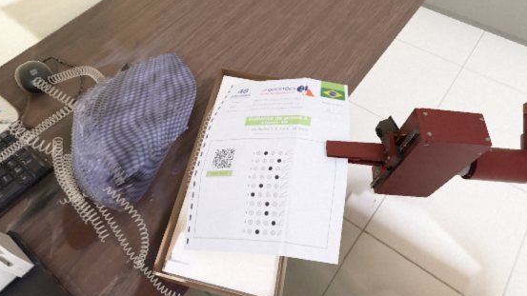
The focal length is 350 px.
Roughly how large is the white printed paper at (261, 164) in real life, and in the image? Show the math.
True size ≈ 20.6 cm
Edges: (193, 158), (346, 173)
Size in pixels = sqrt((346 - 193)^2 + (173 - 158)^2) = 154 px
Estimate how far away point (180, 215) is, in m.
0.474
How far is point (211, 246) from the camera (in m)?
0.419
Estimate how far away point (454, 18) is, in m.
1.900
